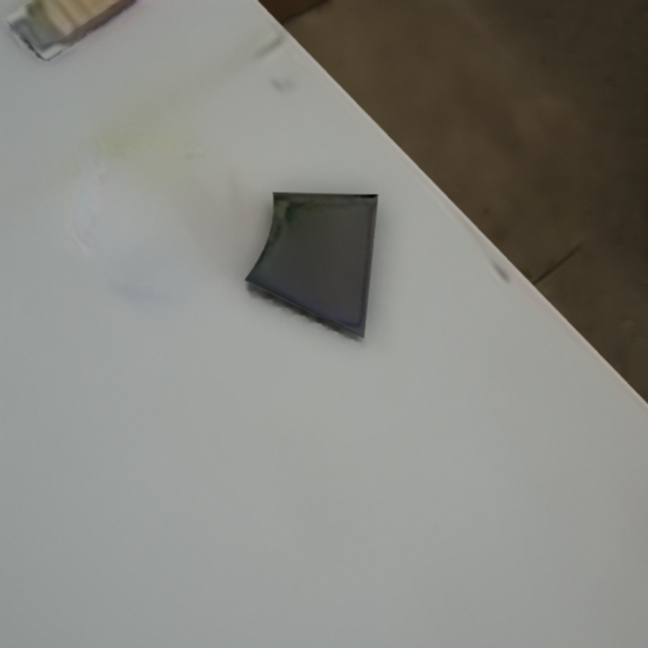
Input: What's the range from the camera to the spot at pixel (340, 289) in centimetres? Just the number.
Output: 20.4
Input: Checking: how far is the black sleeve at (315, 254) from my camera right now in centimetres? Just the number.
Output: 20.2
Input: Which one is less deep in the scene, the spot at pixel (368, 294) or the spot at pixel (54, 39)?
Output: spot at pixel (368, 294)
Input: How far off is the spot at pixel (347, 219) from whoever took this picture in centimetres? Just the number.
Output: 21.1
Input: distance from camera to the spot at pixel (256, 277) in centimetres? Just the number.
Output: 20.3
